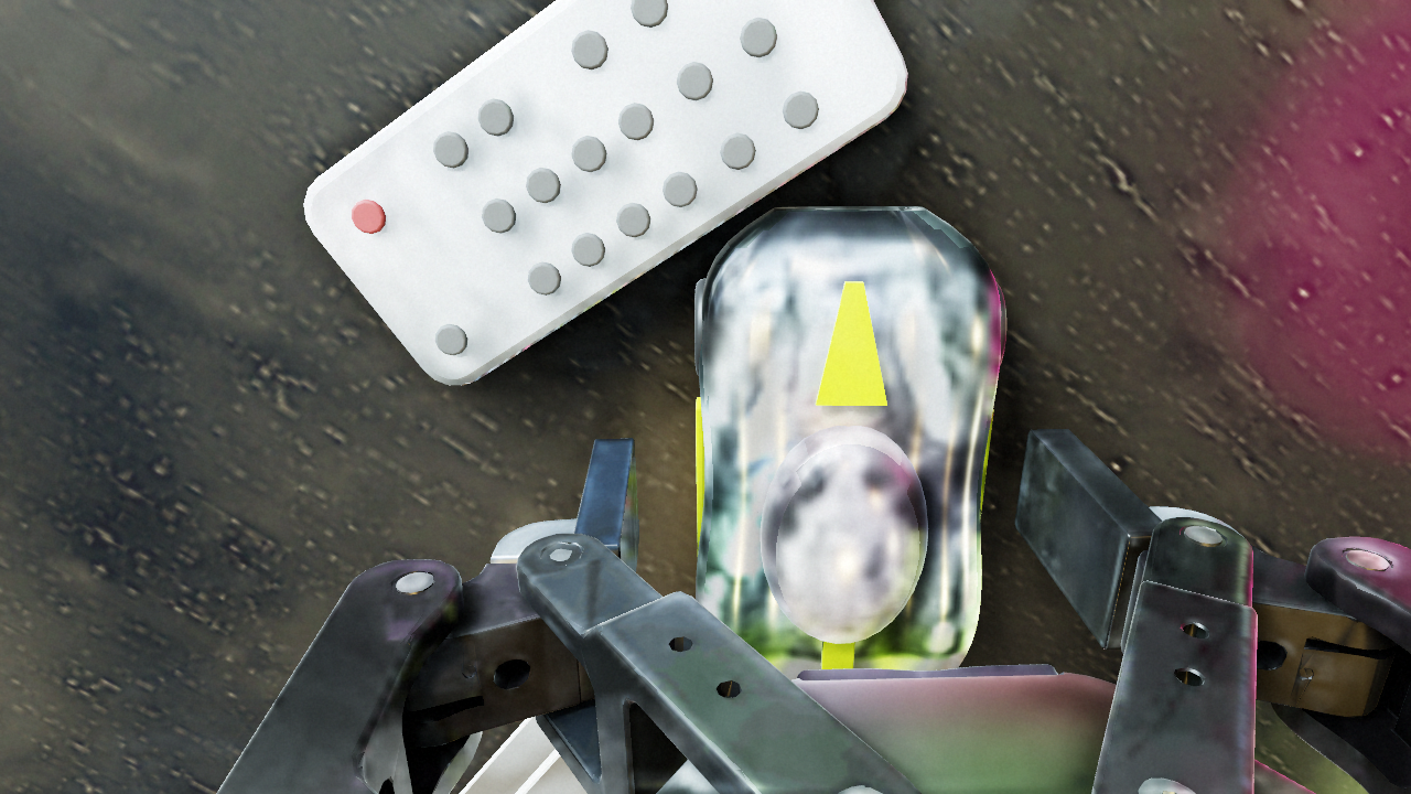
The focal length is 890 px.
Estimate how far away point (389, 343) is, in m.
0.17
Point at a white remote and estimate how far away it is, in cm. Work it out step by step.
Position in the image: (669, 104)
Edges: (530, 18), (679, 251)
Size in the image = √((679 - 530)² + (251 - 18)²) = 277 px
Physical size ≈ 4.4 cm
Depth = focal length × physical size / size in the image = 890 × 4.4 / 277 = 14.1 cm
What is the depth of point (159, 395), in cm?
17.7
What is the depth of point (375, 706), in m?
0.09
